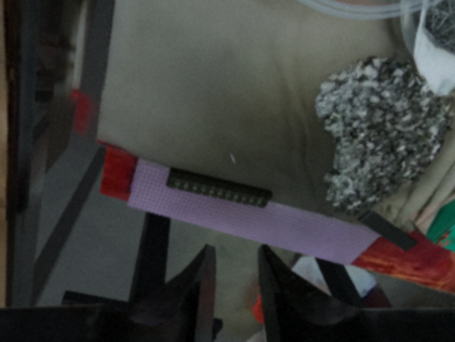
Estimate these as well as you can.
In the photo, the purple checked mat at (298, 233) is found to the right of the gripper.
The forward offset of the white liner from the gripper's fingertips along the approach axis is 4.5 inches.
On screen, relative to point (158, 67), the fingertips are lower.
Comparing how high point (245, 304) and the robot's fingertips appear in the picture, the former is lower.
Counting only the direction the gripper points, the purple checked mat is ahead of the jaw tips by 3.9 inches.
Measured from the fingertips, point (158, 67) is 5.2 inches away.
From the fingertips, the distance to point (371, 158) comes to 6.7 inches.
